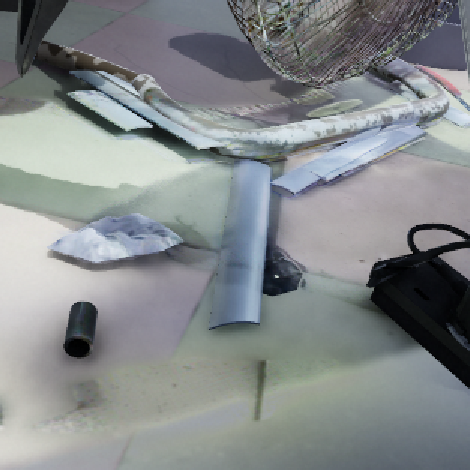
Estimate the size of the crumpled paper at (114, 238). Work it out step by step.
Real span ≈ 9.4 cm
Edges: (49, 249), (171, 229)
Span in the image = √((171 - 49)² + (249 - 229)²) = 124 px
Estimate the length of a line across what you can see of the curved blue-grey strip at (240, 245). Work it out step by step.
Real span ≈ 3.6 cm
Edges: (222, 243), (265, 249)
Span in the image = √((265 - 222)² + (249 - 243)²) = 43 px
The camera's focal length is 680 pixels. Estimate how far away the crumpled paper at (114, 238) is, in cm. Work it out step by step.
Depth = focal length · real span / span in the image = 680 · 9.4 / 124 = 51.5 cm
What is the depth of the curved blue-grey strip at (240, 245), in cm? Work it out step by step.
Depth = focal length · real span / span in the image = 680 · 3.6 / 43 = 56.9 cm
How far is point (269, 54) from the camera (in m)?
0.684
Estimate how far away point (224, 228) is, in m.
0.581
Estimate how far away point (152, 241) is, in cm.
51.7
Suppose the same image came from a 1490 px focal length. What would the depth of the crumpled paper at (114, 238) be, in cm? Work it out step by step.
Depth = focal length · real span / span in the image = 1490 · 9.4 / 124 = 113.0 cm
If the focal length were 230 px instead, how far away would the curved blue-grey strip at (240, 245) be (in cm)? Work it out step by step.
Depth = focal length · real span / span in the image = 230 · 3.6 / 43 = 19.3 cm
